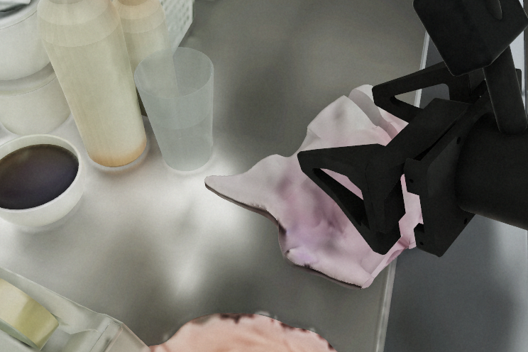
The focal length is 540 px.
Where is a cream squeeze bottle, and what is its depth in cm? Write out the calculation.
Position in the image: (89, 83)
Endpoints: (56, 75), (126, 46)
Apparent size = √((126 − 56)² + (75 − 46)²) = 76 px
Real size ≈ 7.5 cm
Depth = focal length × real size ÷ apparent size = 540 × 7.5 ÷ 76 = 53.3 cm
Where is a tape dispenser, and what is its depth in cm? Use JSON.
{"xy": [20, 328], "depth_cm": 43.5}
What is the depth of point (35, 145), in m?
0.62
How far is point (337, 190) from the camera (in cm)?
33.1
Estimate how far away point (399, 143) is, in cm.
28.1
